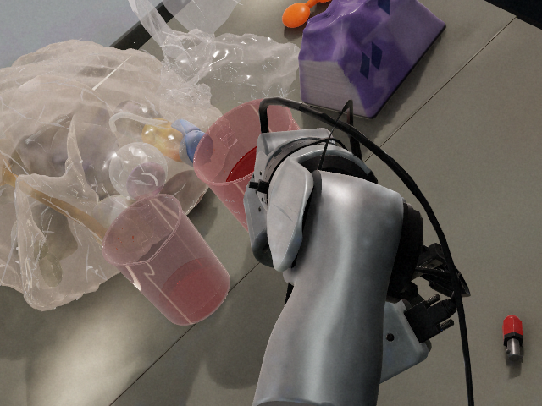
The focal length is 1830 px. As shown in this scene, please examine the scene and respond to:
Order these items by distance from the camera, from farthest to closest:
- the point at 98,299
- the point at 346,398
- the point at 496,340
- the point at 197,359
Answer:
the point at 98,299, the point at 197,359, the point at 496,340, the point at 346,398

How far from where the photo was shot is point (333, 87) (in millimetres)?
1645

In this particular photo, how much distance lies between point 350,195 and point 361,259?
0.039m

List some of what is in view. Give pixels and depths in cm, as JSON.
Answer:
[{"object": "lamp", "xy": [511, 342], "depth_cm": 136.4}]

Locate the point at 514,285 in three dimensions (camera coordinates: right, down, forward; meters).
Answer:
(0.189, 0.064, 1.418)

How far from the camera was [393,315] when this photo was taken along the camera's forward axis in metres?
1.220

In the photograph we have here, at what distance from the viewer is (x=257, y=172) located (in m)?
1.158

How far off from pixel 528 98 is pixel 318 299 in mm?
619

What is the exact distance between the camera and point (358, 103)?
1.637m

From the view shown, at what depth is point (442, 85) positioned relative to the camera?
162.3 centimetres

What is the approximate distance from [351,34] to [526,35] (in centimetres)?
15.4

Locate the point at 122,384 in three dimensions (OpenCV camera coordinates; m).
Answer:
(-0.128, 0.157, 1.579)

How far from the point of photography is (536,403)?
4.362ft

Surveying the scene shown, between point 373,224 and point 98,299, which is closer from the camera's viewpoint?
point 373,224

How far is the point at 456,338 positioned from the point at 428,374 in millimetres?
36

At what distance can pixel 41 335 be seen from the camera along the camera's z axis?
1.682 meters

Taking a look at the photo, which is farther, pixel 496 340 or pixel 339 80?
pixel 339 80

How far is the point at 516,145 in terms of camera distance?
59.94 inches
